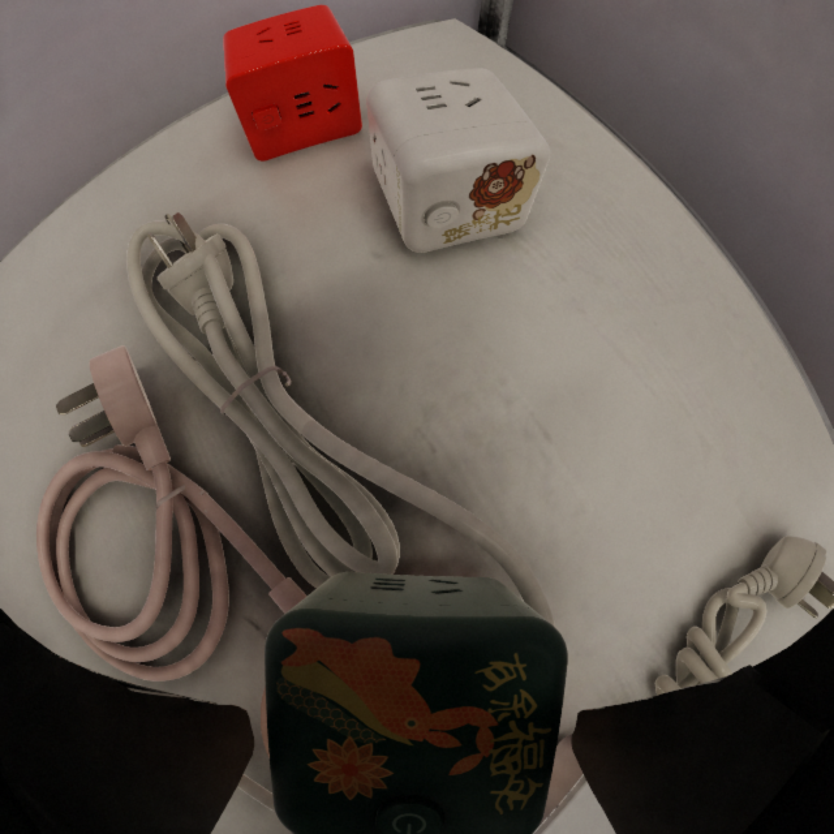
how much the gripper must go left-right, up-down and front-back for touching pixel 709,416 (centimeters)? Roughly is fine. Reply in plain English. That's 14 cm right, 7 cm up and 8 cm forward.
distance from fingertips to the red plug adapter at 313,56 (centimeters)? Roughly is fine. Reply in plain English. The gap is 24 cm.
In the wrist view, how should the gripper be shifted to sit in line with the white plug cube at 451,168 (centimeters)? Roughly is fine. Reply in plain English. 1 cm right and 15 cm up should do it.
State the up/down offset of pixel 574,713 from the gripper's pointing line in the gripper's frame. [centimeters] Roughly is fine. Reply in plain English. That's 5 cm down, gripper frame.
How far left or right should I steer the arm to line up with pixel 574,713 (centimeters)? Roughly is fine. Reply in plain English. 7 cm right, approximately.
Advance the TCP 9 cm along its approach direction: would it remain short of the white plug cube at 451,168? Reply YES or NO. NO
